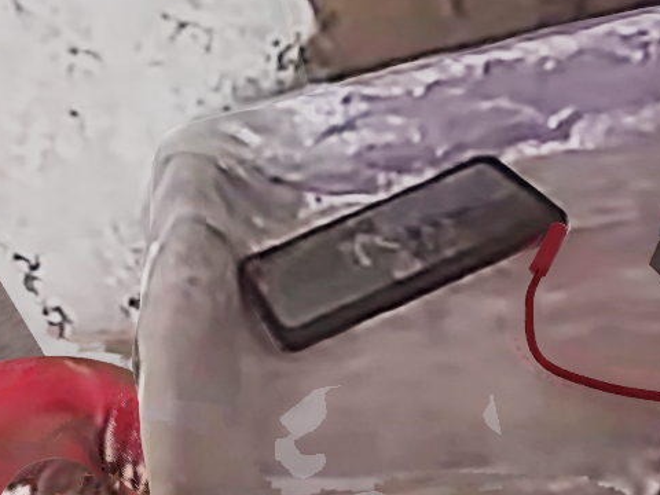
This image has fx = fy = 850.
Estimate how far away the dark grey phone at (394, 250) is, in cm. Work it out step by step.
Real span: about 16.4 cm
Edge pixels: (254, 312), (537, 188)
Span in the image = sqrt((537 - 254)^2 + (312 - 188)^2) = 309 px
Depth = focal length * real span / span in the image = 850 * 16.4 / 309 = 45.1 cm
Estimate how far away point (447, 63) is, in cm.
48.4
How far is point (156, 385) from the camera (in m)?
0.354
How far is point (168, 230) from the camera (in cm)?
43.9
